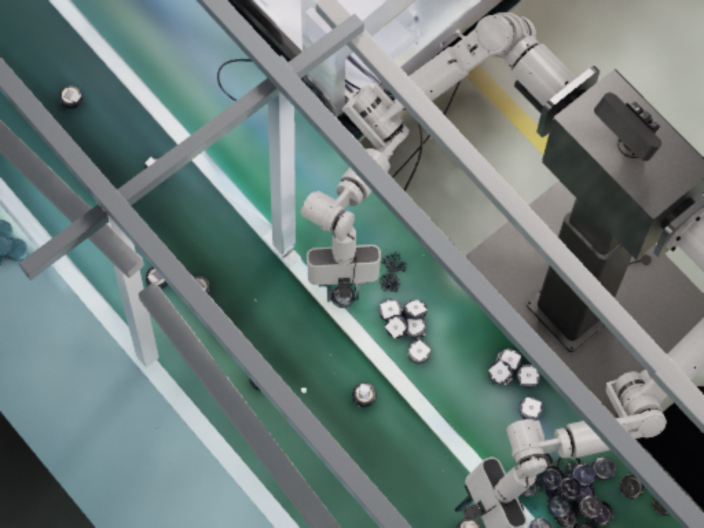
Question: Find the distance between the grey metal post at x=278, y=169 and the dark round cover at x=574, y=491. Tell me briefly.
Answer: Somewhere around 3 feet.

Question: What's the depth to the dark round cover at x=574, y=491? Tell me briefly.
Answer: Estimated at 14 feet.

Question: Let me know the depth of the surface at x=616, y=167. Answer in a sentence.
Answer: That's 13 feet.

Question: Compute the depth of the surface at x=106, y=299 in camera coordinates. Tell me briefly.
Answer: Estimated at 15 feet.

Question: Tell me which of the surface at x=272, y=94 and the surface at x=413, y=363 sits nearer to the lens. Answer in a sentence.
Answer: That's the surface at x=272, y=94.

